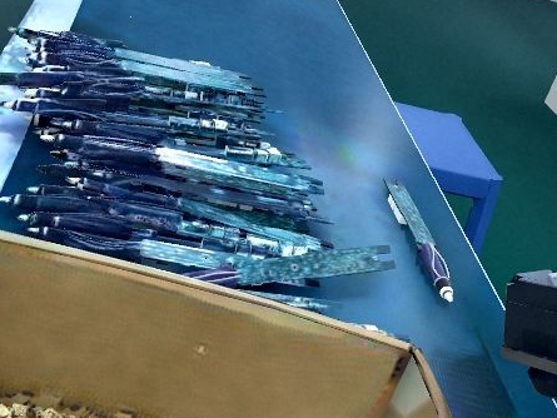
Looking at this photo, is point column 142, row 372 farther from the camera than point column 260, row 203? No
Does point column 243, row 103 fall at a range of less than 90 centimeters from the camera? Yes
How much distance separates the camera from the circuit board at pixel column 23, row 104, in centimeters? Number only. 45.7
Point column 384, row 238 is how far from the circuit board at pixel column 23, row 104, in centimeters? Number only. 23.3
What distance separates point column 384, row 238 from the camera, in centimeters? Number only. 53.1
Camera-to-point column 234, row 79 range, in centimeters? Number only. 57.8
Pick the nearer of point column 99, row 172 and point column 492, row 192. point column 99, row 172
